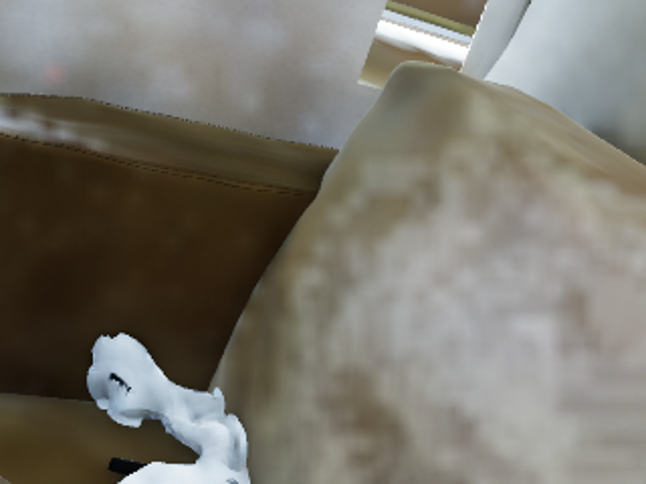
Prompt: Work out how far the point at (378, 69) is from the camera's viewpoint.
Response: 111.6 centimeters

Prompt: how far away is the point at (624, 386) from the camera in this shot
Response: 49.4 centimeters

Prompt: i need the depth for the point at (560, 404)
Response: 51.6 centimeters

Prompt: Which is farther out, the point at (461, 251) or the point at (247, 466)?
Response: the point at (247, 466)

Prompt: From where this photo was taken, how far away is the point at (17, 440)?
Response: 74.4 centimeters

